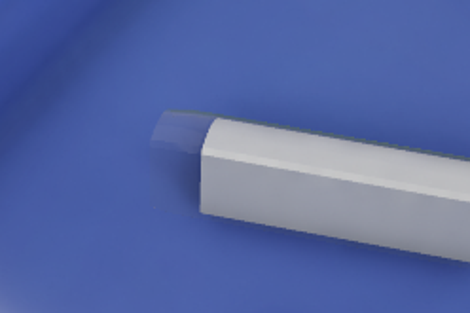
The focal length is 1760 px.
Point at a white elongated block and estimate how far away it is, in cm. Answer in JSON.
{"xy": [379, 186], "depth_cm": 31.5}
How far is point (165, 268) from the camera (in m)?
0.333
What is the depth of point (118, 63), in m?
0.351
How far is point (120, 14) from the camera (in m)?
0.355
